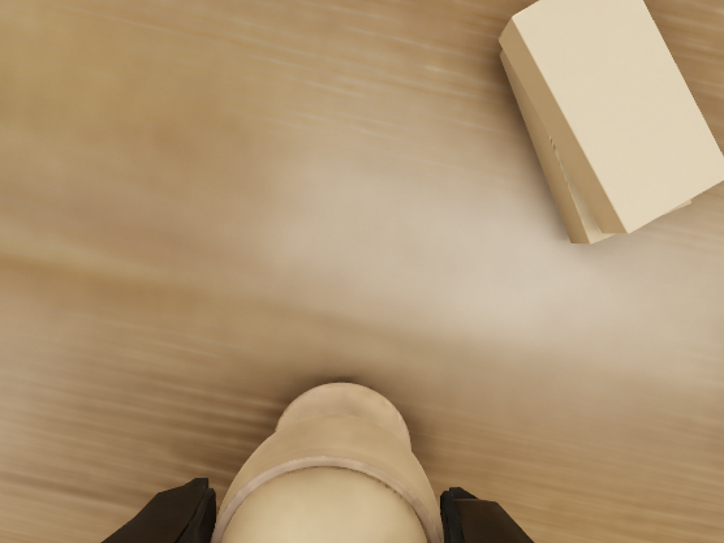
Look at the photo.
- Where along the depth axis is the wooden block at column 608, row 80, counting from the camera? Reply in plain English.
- The wooden block at column 608, row 80 appears at a camera distance of 12.8 cm.
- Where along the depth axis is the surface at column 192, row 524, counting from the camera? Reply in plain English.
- The surface at column 192, row 524 appears at a camera distance of 10.0 cm.
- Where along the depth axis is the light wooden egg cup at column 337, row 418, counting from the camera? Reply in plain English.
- The light wooden egg cup at column 337, row 418 appears at a camera distance of 11.8 cm.
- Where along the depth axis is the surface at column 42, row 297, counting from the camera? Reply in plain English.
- The surface at column 42, row 297 appears at a camera distance of 16.4 cm.
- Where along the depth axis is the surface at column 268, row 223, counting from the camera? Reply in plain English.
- The surface at column 268, row 223 appears at a camera distance of 16.1 cm.
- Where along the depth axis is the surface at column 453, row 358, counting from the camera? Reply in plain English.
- The surface at column 453, row 358 appears at a camera distance of 16.3 cm.
